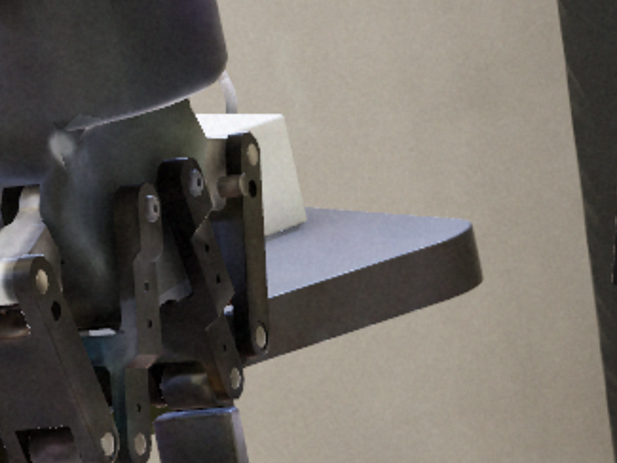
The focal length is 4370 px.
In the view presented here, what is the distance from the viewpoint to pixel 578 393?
9.196 feet

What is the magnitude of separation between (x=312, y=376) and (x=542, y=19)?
0.274m

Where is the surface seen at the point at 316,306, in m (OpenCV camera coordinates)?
(0.002, 0.023, 1.363)

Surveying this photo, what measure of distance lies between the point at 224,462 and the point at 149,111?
0.110 meters

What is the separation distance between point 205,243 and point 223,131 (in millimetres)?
346

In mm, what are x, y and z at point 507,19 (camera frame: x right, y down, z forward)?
(126, -134, 2761)

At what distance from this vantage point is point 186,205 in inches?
43.01

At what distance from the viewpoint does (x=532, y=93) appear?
277.3 centimetres

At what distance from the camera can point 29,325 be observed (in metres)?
1.036

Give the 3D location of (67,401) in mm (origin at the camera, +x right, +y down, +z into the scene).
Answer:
(-58, 41, 1045)

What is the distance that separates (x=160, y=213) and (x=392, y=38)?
5.420ft

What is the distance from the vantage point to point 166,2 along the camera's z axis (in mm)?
1056

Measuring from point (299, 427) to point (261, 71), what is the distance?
8.79 inches

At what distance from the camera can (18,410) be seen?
3.449 ft

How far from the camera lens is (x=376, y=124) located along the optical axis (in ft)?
8.932

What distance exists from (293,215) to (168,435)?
34.4cm

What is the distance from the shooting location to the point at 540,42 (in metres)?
2.773

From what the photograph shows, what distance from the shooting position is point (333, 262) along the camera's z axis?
138.8 cm
